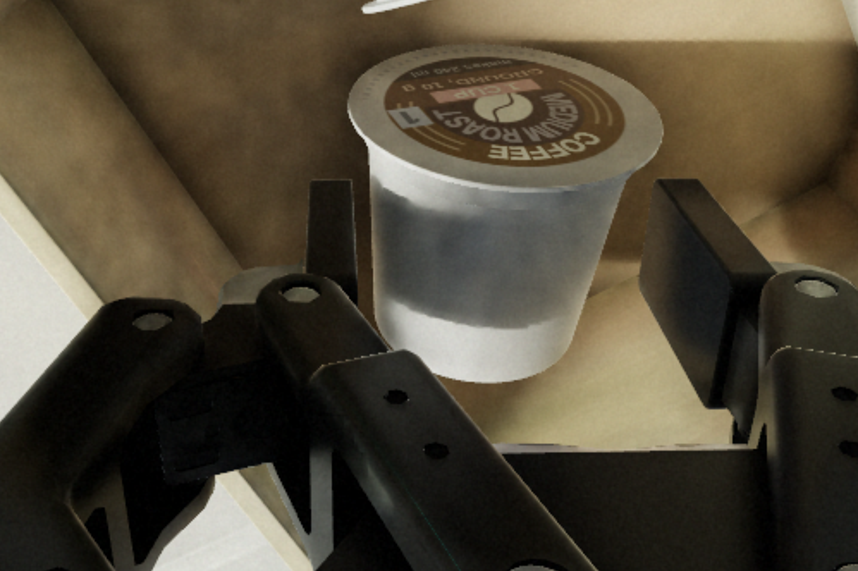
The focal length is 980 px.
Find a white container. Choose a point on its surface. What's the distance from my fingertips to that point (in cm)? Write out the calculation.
Where the fingertips would meet: at (495, 232), depth ≈ 17.2 cm
White container: at (514, 167), depth ≈ 14.3 cm
Forward = object depth - fingertip depth = 14.3 - 17.2 = -2.9 cm
Right of the fingertips ≈ -0.2 cm
Down from the fingertips ≈ -0.8 cm
Distance = √(forward² + right² + down²) = √((-2.9)² + (-0.2)² + (-0.8)²) = 3.0 cm
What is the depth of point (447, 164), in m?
0.144
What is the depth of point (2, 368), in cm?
21.7
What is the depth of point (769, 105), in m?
0.186
